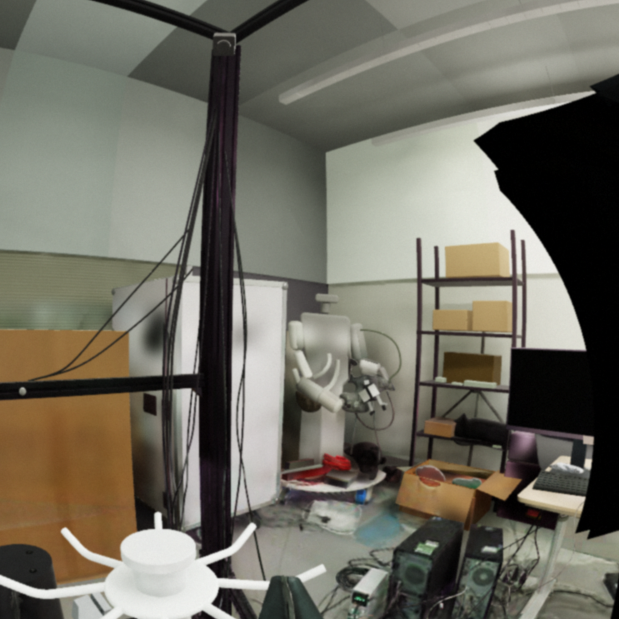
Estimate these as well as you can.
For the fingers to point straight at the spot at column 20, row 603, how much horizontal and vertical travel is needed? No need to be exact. left by 6 in / down by 5 in
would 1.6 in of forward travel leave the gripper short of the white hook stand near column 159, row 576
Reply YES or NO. NO
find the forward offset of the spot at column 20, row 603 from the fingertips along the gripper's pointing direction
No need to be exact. 3 in
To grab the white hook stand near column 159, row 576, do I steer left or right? left
